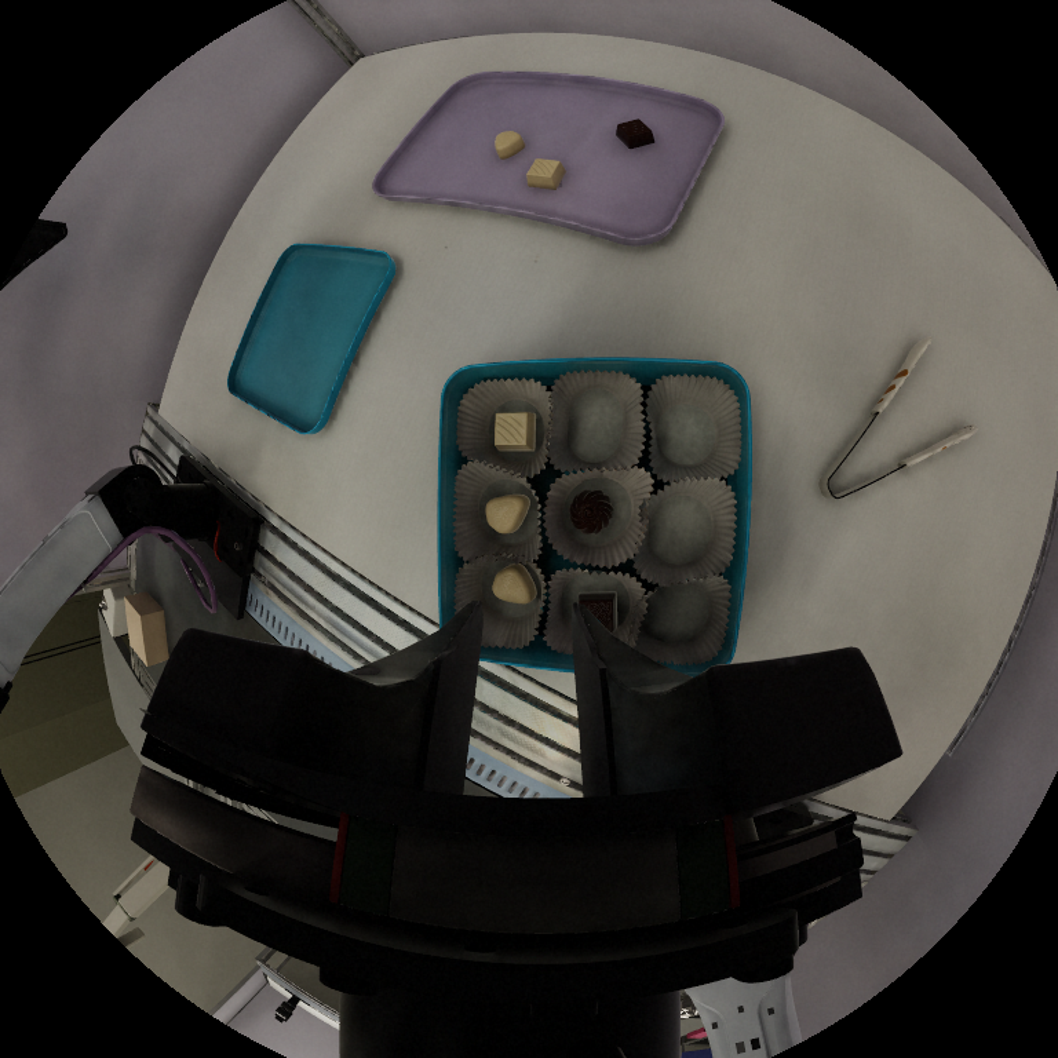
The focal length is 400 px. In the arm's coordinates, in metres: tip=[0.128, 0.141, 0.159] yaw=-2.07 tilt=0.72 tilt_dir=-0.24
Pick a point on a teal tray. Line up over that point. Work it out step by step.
Teal tray: at (323, 283)
Going straight down, the gripper lands at: (573, 552)
Error right in the image ≈ -0.251 m
Error up in the image ≈ 0.257 m
Image right, in the arm's axes = (cos(yaw), sin(yaw)) = (cos(-2.07), sin(-2.07)) = (-0.479, -0.878)
Image up, in the arm's axes = (-sin(yaw), cos(yaw)) = (0.878, -0.479)
Move = error right · image right + error up · image up = -0.251 · (-0.479, -0.878) + 0.257 · (0.878, -0.479) = (0.346, 0.097) m
Target = tip + move = (0.128, 0.141) + (0.346, 0.097) = (0.474, 0.238) m
Length of the move = √(0.346² + 0.097²) = 0.359 m
Already lined up (within 0.02 m)? 0.359 ≥ 0.02, so no
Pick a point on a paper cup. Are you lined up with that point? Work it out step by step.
Paper cup: at (685, 539)
Going straight down, the gripper lands at: (573, 552)
Error right in the image ≈ 0.074 m
Error up in the image ≈ 0.008 m
Image right, in the arm's axes = (cos(yaw), sin(yaw)) = (cos(-2.07), sin(-2.07)) = (-0.479, -0.878)
Image up, in the arm's axes = (-sin(yaw), cos(yaw)) = (0.878, -0.479)
Move = error right · image right + error up · image up = 0.074 · (-0.479, -0.878) + 0.008 · (0.878, -0.479) = (-0.028, -0.069) m
Target = tip + move = (0.128, 0.141) + (-0.028, -0.069) = (0.100, 0.072) m
Length of the move = √((-0.028)² + (-0.069)²) = 0.074 m
Lined up (within 0.02 m)? 0.074 ≥ 0.02, so no
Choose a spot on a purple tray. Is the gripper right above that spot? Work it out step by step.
Purple tray: at (557, 127)
Going straight down, the gripper lands at: (573, 552)
Error right in the image ≈ -0.008 m
Error up in the image ≈ 0.394 m
Image right, in the arm's axes = (cos(yaw), sin(yaw)) = (cos(-2.07), sin(-2.07)) = (-0.479, -0.878)
Image up, in the arm's axes = (-sin(yaw), cos(yaw)) = (0.878, -0.479)
Move = error right · image right + error up · image up = -0.008 · (-0.479, -0.878) + 0.394 · (0.878, -0.479) = (0.350, -0.182) m
Target = tip + move = (0.128, 0.141) + (0.350, -0.182) = (0.478, -0.041) m
Length of the move = √(0.350² + (-0.182)²) = 0.394 m
Lined up (within 0.02 m)? 0.394 ≥ 0.02, so no
